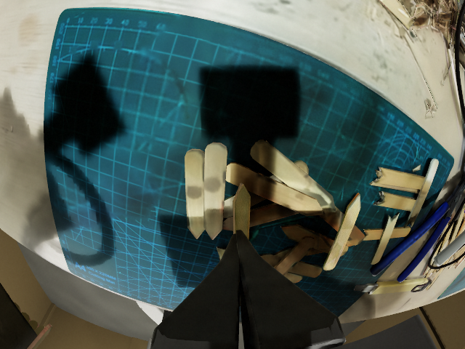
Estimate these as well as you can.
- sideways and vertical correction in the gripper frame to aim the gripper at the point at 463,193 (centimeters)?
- 23.2 cm to the right, then 1.2 cm up
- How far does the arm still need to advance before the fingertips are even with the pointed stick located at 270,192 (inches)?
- about 0.3 in
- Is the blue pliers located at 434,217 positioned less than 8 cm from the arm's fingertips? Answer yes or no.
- no
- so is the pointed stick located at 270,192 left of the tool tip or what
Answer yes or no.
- no
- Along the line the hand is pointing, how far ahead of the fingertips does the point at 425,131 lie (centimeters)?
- about 1.4 cm
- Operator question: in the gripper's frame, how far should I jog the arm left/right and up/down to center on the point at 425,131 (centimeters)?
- 12.9 cm to the right, then 6.5 cm up
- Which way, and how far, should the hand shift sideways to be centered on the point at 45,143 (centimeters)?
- 12.7 cm to the left
